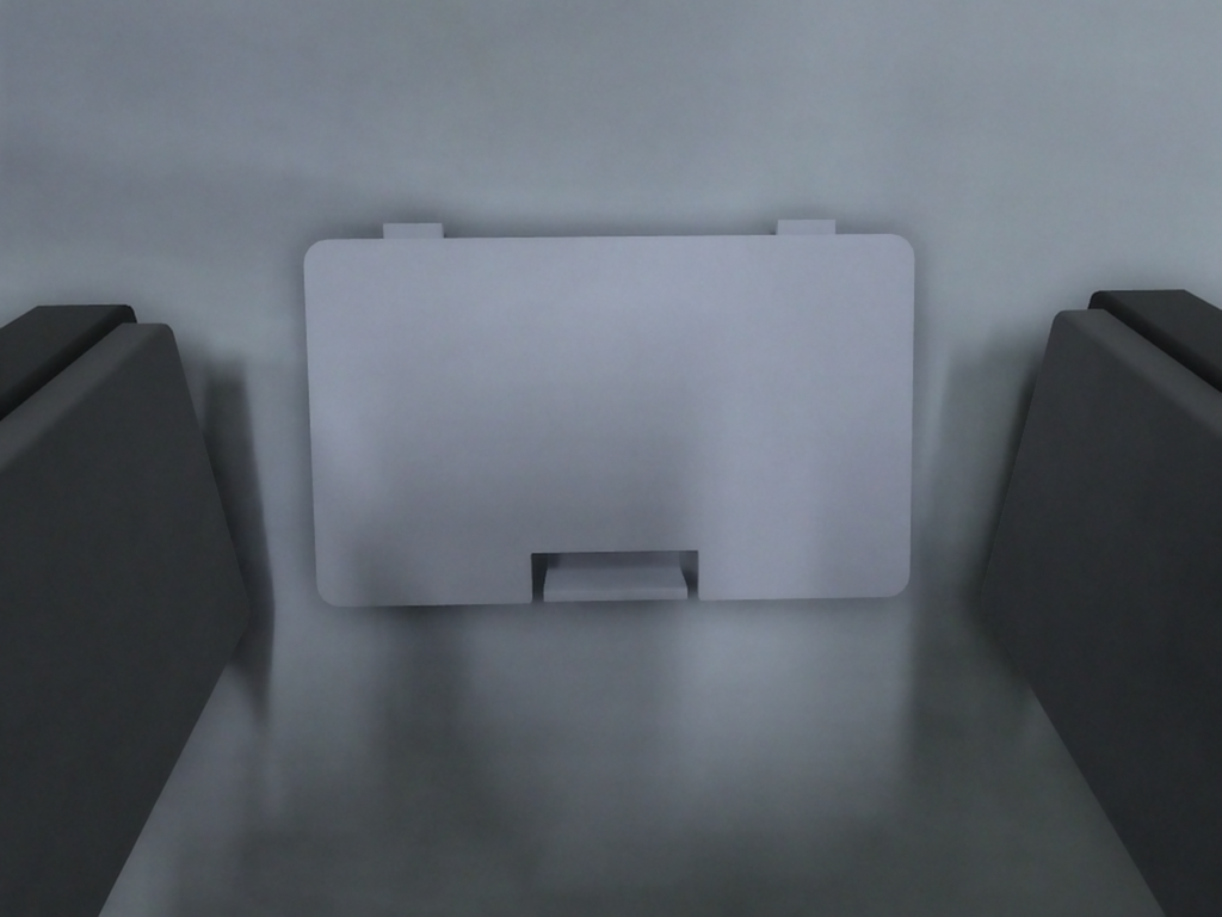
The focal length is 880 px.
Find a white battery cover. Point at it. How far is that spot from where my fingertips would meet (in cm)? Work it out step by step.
Where the fingertips would meet: pixel (616, 473), depth ≈ 6.9 cm
White battery cover: pixel (444, 486), depth ≈ 7.3 cm
Forward = object depth - fingertip depth = 7.3 - 6.9 = 0.4 cm
Right of the fingertips ≈ -1.4 cm
Down from the fingertips ≈ 0.1 cm
Total distance = √(forward² + right² + down²) = √(0.4² + (-1.4)² + 0.1²) = 1.5 cm
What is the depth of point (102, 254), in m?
0.075
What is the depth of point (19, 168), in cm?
7.4
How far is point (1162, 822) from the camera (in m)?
0.051
